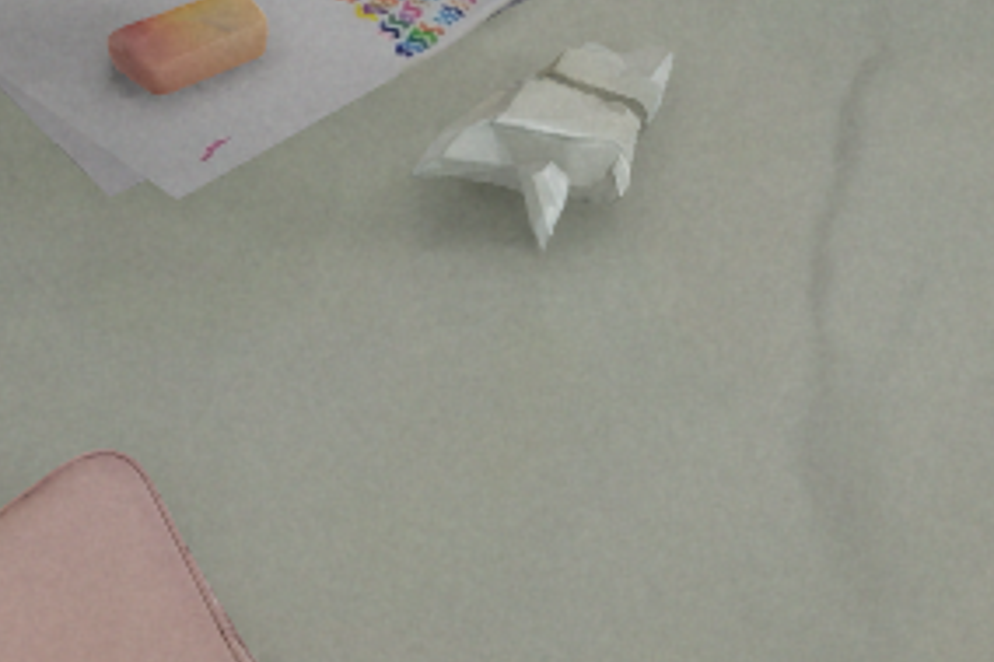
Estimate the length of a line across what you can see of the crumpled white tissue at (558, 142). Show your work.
Actual size ≈ 6.7 cm
Edge pixels: (518, 83), (599, 202)
Size in the image = √((599 - 518)² + (202 - 83)²) = 144 px
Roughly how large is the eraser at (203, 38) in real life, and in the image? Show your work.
Actual size ≈ 8.2 cm
Edge pixels: (118, 69), (265, 16)
Size in the image = √((265 - 118)² + (69 - 16)²) = 156 px
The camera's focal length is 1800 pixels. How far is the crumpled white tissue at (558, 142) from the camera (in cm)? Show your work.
Distance from the camera = focal length × actual size / size in the image = 1800 × 6.7 / 144 = 83.8 cm
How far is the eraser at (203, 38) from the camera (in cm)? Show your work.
Distance from the camera = focal length × actual size / size in the image = 1800 × 8.2 / 156 = 94.6 cm
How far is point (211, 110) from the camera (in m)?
0.923
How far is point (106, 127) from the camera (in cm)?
91.3
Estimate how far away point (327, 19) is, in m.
0.986
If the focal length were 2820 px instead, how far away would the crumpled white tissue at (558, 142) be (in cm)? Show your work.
Distance from the camera = focal length × actual size / size in the image = 2820 × 6.7 / 144 = 131.2 cm
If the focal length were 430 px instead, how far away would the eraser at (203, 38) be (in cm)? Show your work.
Distance from the camera = focal length × actual size / size in the image = 430 × 8.2 / 156 = 22.6 cm
